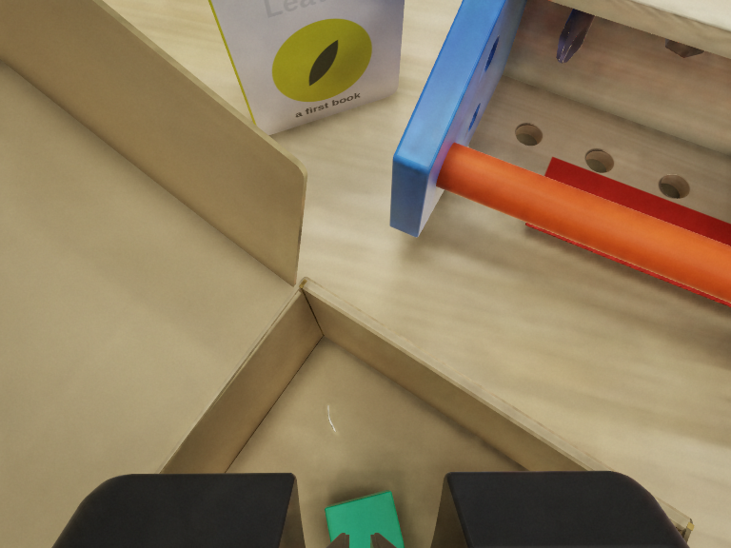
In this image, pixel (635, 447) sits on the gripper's right.
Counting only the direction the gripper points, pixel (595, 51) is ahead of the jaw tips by 17 centimeters.
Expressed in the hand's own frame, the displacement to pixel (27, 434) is 10 centimeters left, 3 centimeters up and 2 centimeters forward.
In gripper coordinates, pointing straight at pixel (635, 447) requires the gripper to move down.
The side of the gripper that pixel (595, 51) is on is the right.
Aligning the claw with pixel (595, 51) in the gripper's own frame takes 12 centimeters right and 14 centimeters up.
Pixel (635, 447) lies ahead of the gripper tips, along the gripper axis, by 7 centimeters.
